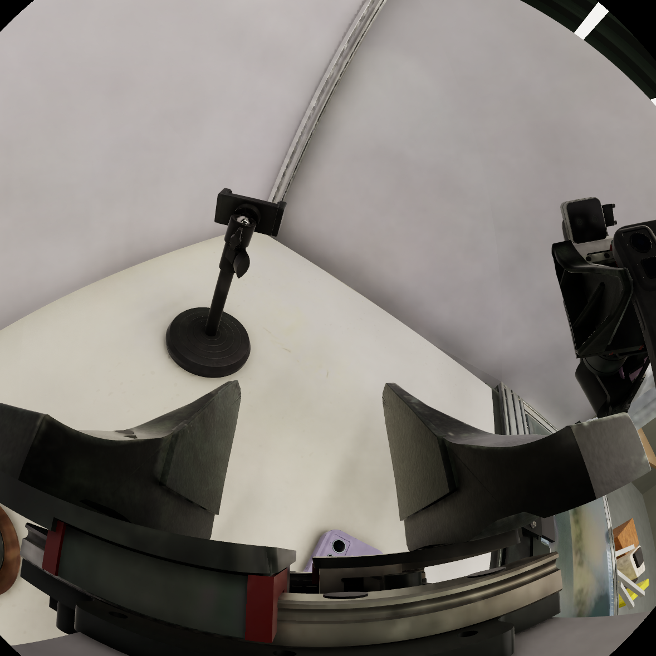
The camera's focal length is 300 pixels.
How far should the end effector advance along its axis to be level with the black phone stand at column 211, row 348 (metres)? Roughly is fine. 0.14 metres.
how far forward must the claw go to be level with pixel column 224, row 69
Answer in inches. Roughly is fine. 16 inches.
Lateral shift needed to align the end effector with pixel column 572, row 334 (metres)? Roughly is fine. Right: 0.19 metres.
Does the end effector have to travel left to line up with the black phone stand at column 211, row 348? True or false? True.
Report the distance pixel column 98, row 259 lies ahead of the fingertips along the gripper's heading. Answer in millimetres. 228 millimetres.
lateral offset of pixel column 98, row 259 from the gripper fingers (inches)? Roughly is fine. Left: 12 inches.
